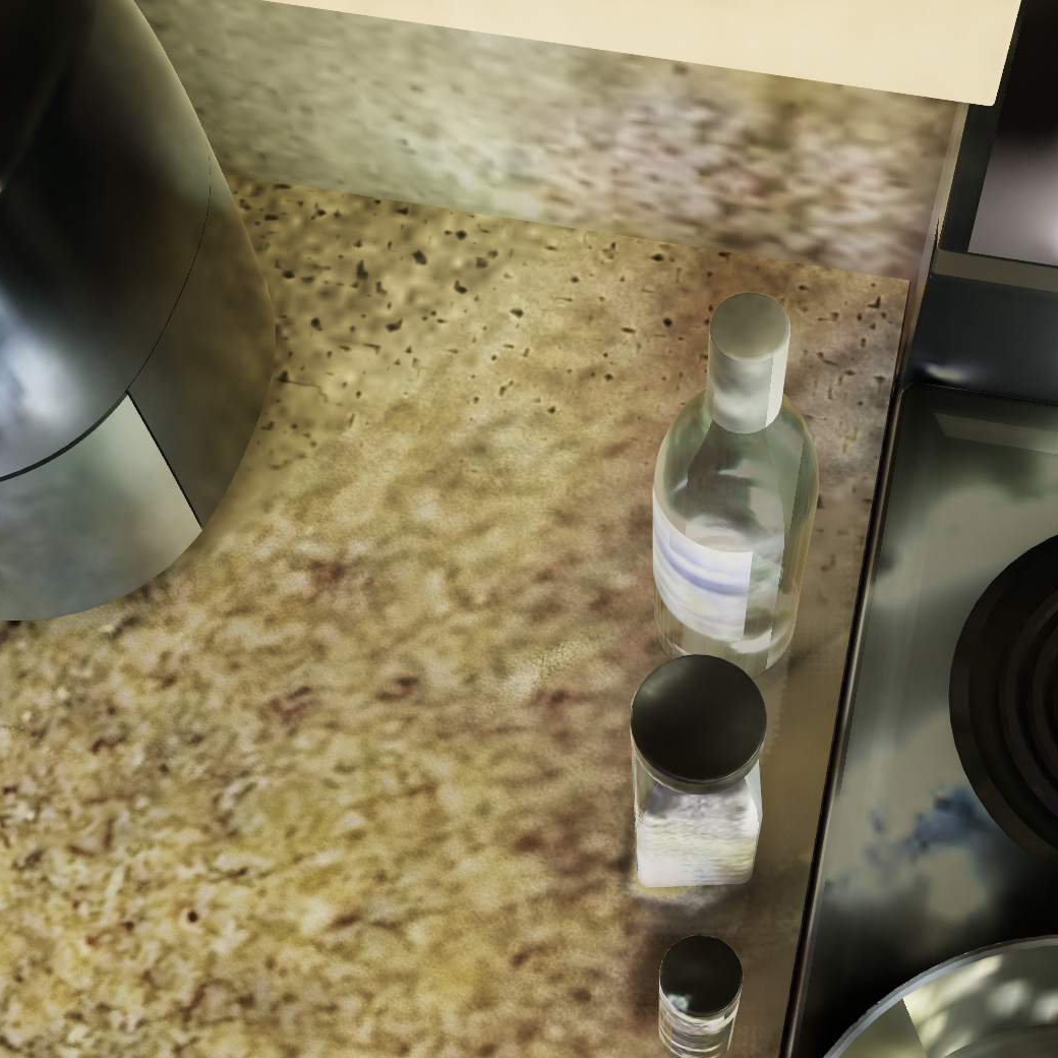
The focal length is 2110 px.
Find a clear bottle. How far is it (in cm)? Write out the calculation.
Location: (742, 615)
Opposite edges: (653, 527), (810, 538)
Size in pixels = sqrt((810 - 653)**2 + (538 - 527)**2) = 157 px
Actual size ~ 6.6 cm
Distance from the camera = focal length * actual size / size in pixels = 2110 * 6.6 / 157 = 88.7 cm
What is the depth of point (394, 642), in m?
1.035
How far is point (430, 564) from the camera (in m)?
1.048
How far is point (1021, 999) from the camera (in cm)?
86.7
